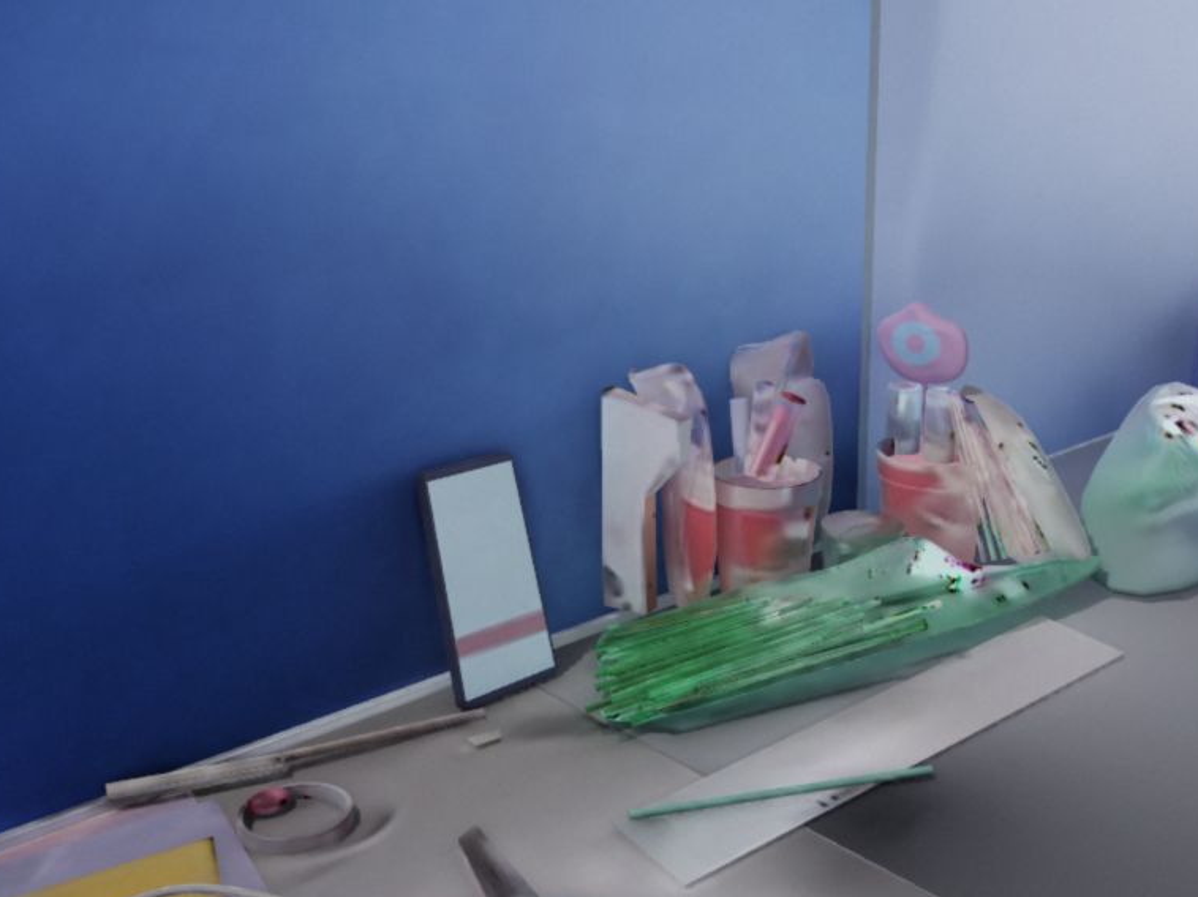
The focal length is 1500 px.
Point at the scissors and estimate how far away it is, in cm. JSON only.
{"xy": [509, 893], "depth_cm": 77.9}
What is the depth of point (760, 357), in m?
1.18
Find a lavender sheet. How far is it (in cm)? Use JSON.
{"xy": [231, 858], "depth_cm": 81.3}
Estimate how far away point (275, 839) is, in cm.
81.9
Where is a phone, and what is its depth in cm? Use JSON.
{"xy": [490, 602], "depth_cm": 100.2}
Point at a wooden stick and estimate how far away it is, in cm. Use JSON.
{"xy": [256, 765], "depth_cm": 89.1}
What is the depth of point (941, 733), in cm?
96.1
